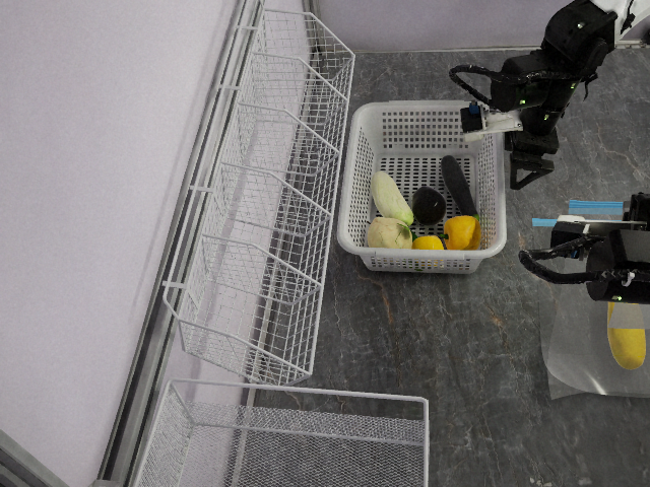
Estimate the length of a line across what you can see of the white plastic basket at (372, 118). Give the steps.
Physical size ≈ 26.8 cm
Edge pixels: (342, 187), (504, 187)
Size in pixels = 504 - 342 = 162 px
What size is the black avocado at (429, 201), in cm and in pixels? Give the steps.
Physical size ≈ 7.1 cm
Edge pixels: (429, 186), (429, 226)
Size in pixels = 226 - 186 = 40 px
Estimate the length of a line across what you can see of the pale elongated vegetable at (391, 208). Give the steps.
Physical size ≈ 4.9 cm
Edge pixels: (381, 215), (405, 200)
Size in pixels = √((405 - 381)² + (215 - 200)²) = 28 px
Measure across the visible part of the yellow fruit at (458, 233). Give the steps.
Physical size ≈ 6.1 cm
Edge pixels: (444, 233), (481, 233)
Size in pixels = 481 - 444 = 37 px
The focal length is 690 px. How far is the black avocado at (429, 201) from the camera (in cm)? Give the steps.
Depth = focal length × physical size / size in pixels = 690 × 7.1 / 40 = 122.5 cm
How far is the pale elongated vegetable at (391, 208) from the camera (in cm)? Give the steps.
Depth = focal length × physical size / size in pixels = 690 × 4.9 / 28 = 120.8 cm
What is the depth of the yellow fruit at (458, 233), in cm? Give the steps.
Depth = focal length × physical size / size in pixels = 690 × 6.1 / 37 = 113.8 cm
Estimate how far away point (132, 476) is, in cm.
64.1
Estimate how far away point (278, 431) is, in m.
0.738
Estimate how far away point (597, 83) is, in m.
1.408
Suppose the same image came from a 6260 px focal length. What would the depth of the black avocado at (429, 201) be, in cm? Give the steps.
Depth = focal length × physical size / size in pixels = 6260 × 7.1 / 40 = 1111.2 cm
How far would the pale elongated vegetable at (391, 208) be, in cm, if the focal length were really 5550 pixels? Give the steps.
Depth = focal length × physical size / size in pixels = 5550 × 4.9 / 28 = 971.3 cm
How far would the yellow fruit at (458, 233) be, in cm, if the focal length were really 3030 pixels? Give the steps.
Depth = focal length × physical size / size in pixels = 3030 × 6.1 / 37 = 499.5 cm
